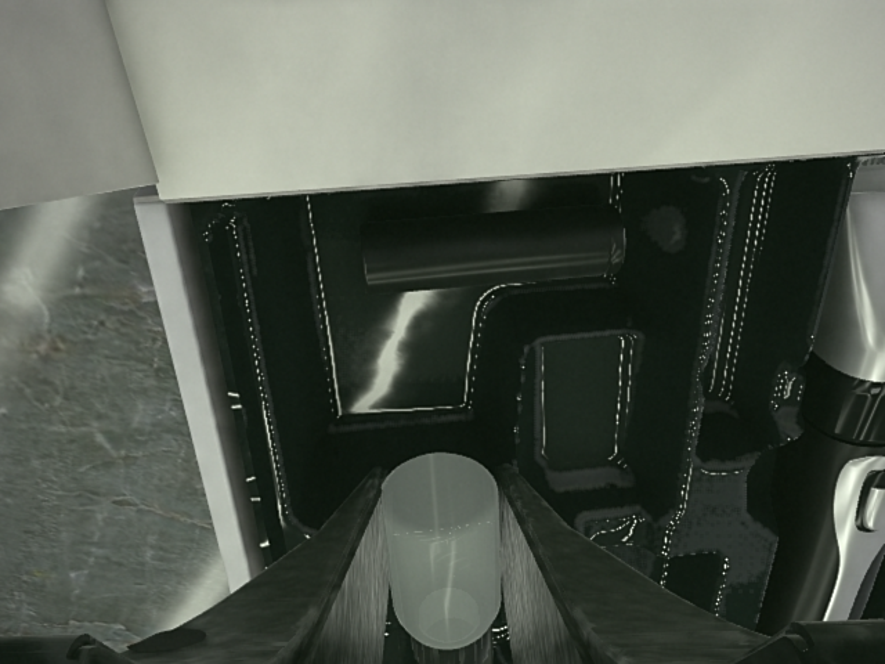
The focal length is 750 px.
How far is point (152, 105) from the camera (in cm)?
12.2
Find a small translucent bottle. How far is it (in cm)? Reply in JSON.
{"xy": [421, 538], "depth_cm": 11.7}
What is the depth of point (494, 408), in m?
0.214
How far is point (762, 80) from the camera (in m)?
0.133
